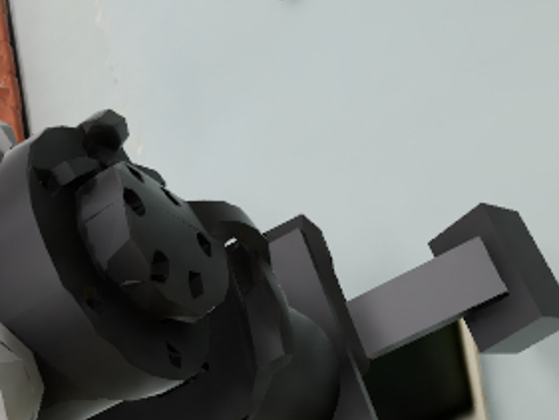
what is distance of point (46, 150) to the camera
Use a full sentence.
Point (46, 150) appears at a camera distance of 14.6 cm.
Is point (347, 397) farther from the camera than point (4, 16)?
no
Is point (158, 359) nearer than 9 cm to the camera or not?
no
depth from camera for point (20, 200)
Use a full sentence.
The depth of point (20, 200) is 13.4 cm.
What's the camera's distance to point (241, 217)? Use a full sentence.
In this image, the depth of point (241, 217) is roughly 18.5 cm.
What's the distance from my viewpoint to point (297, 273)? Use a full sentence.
The distance from the camera to point (297, 273) is 27.5 cm.
